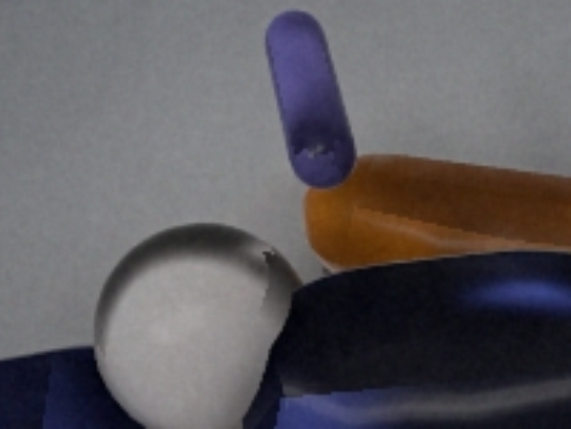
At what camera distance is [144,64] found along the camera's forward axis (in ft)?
0.88

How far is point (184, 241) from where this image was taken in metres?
0.16

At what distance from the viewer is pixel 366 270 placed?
0.16m

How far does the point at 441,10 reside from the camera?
254 millimetres

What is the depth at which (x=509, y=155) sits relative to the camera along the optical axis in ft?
0.72

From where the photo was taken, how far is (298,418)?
5.75 inches

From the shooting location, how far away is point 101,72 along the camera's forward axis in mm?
269

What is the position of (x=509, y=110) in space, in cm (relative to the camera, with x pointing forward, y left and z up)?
(22.7, -4.7, 2.2)

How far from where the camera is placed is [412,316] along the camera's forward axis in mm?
150

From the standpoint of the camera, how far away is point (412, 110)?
234 millimetres
